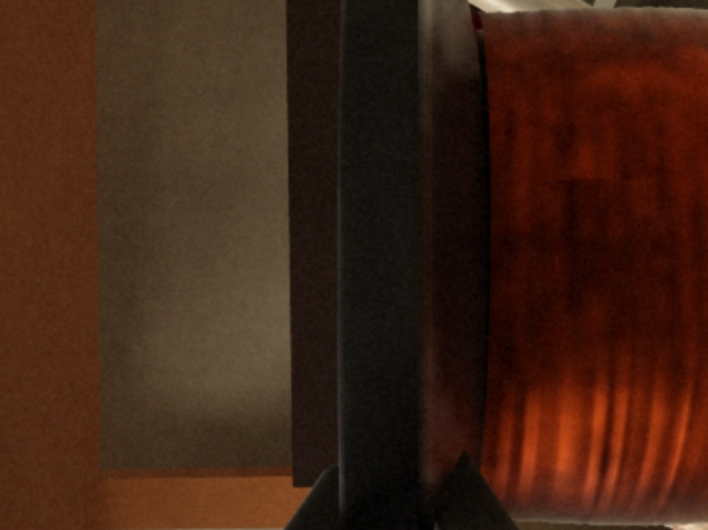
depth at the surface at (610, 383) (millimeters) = 112
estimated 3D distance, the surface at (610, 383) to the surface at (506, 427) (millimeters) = 12
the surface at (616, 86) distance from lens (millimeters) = 116
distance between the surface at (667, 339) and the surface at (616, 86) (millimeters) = 28
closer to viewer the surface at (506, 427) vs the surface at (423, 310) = surface at (423, 310)
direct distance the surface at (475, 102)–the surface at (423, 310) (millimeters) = 36
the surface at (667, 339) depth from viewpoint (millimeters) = 110
